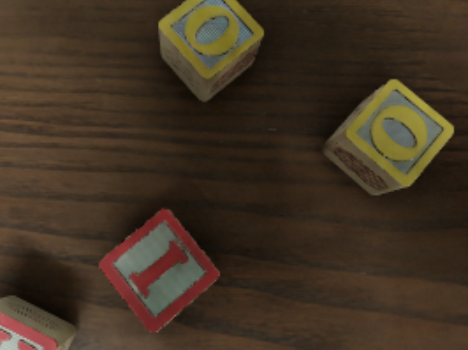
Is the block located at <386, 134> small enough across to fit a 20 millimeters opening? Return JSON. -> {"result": false}
